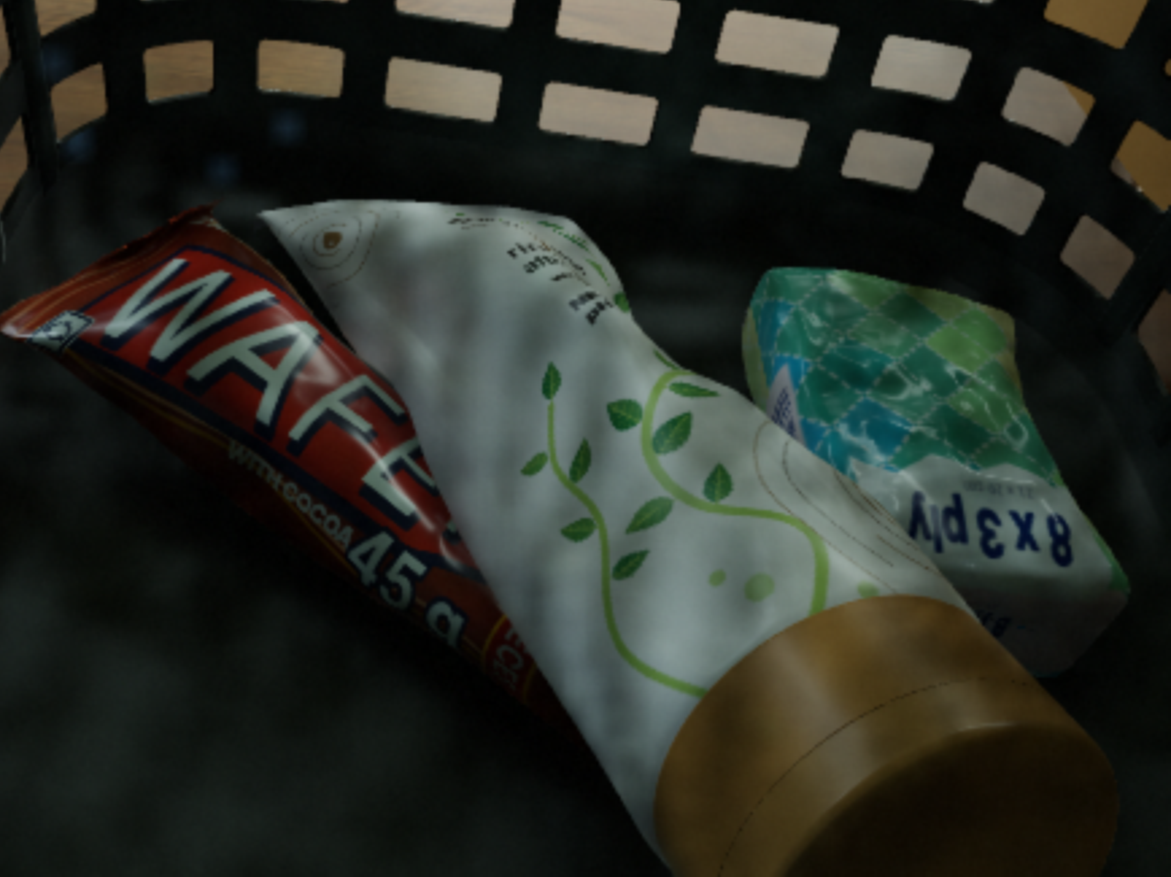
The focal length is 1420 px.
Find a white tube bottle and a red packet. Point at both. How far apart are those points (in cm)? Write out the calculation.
White tube bottle: at (708, 543), depth ≈ 17.1 cm
Red packet: at (298, 454), depth ≈ 22.3 cm
Difference across the image ≈ 5.6 cm
Depth difference = 22.3 − 17.1 = 5.2 cm
Total distance = √(difference across the image² + depth difference²) = √(5.6² + 5.2²) = 7.6 cm
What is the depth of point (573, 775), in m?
0.218
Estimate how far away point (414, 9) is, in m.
0.466
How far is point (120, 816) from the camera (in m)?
0.202
